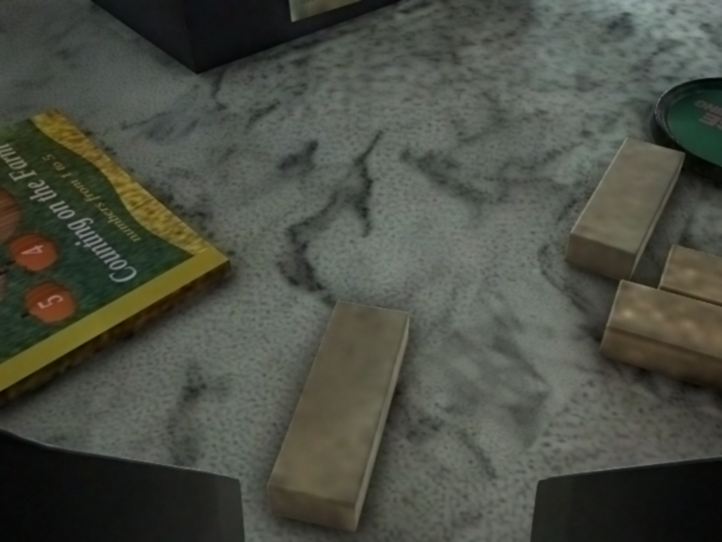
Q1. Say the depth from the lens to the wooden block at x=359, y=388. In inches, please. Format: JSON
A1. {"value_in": 9.7}

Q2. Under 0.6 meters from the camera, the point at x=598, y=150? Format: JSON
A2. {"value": true}

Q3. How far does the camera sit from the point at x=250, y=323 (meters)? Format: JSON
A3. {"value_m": 0.287}

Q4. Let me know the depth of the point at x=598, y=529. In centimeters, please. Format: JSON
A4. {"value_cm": 8.0}

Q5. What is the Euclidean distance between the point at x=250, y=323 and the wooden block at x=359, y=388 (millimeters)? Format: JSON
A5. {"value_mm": 59}

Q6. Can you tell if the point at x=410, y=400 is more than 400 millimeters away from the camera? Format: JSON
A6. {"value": false}

